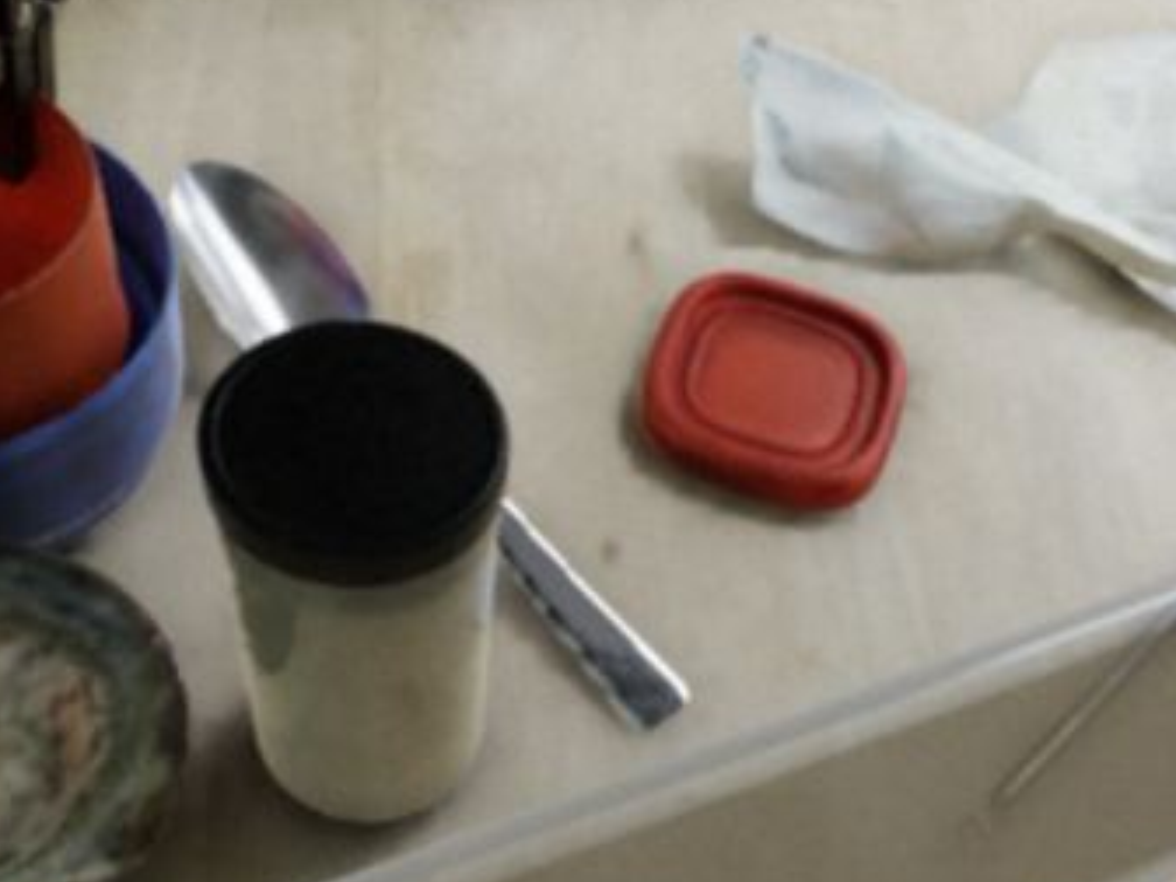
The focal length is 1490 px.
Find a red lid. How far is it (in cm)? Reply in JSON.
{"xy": [778, 425], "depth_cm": 38.5}
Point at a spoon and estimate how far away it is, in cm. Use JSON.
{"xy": [246, 278], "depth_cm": 37.5}
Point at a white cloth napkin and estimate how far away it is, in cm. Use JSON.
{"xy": [1170, 166], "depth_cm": 47.4}
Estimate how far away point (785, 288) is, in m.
0.406
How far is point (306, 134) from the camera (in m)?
0.418
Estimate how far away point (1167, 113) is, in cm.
48.4
